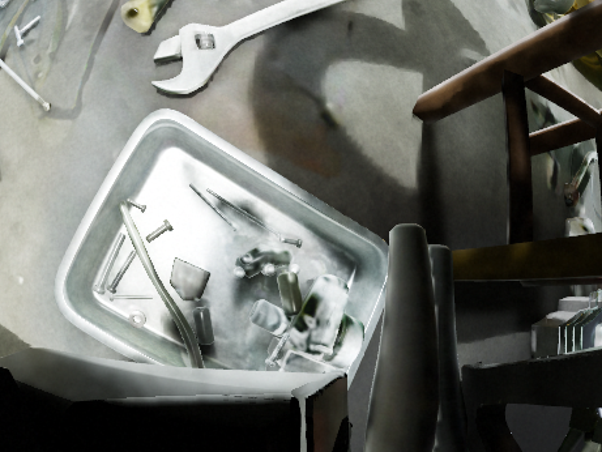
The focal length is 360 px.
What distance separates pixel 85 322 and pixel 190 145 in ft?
0.52

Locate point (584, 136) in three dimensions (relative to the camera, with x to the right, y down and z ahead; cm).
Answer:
(31.7, -9.7, 31.0)

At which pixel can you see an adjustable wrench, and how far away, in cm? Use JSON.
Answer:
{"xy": [173, 47], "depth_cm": 27.8}

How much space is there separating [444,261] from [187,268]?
232 millimetres

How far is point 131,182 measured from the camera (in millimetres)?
261

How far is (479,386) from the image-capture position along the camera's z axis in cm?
6.4

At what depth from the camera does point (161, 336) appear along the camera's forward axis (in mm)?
268

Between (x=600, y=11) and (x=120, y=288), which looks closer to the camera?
(x=600, y=11)

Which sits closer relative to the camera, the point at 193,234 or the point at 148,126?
the point at 148,126

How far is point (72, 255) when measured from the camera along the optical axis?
0.23 m

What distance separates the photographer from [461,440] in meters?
0.07

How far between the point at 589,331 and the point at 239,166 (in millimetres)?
408

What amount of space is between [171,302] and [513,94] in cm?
30.6

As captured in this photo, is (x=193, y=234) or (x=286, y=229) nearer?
(x=193, y=234)

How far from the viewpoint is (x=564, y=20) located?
0.587 feet

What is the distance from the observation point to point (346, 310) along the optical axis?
1.025 feet

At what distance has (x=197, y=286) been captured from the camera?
0.28 metres

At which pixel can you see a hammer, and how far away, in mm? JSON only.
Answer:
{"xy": [141, 8], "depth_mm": 257}

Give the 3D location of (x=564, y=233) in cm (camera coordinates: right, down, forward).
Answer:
(37.9, 1.7, 42.7)
